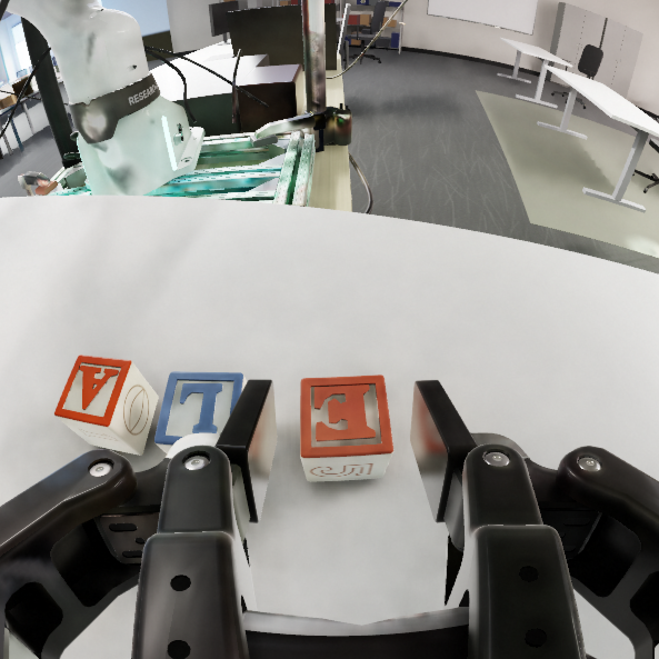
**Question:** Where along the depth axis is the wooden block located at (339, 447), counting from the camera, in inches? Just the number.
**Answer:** 4.5

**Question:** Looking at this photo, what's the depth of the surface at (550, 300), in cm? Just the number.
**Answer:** 19.3

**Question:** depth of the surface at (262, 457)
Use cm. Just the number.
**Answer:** 8.7

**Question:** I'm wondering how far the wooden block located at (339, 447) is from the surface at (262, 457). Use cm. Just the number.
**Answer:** 3.3

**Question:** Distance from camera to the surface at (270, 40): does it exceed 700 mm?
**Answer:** Yep

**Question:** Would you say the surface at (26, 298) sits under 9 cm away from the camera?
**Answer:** Nope

